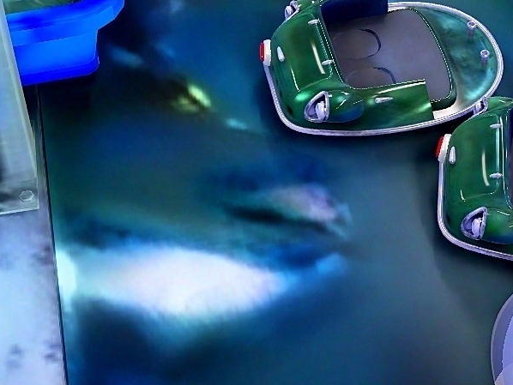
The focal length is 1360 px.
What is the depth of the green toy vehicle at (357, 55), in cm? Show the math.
True size ≈ 17.4 cm
Edges: (268, 83), (477, 20)
Size in pixels = sqrt((477 - 268)^2 + (83 - 20)^2) = 218 px
Distance from the camera = focal length * true size / size in pixels = 1360 * 17.4 / 218 = 108.6 cm
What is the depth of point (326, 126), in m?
1.004
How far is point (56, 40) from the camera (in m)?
1.041
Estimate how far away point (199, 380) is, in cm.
88.5
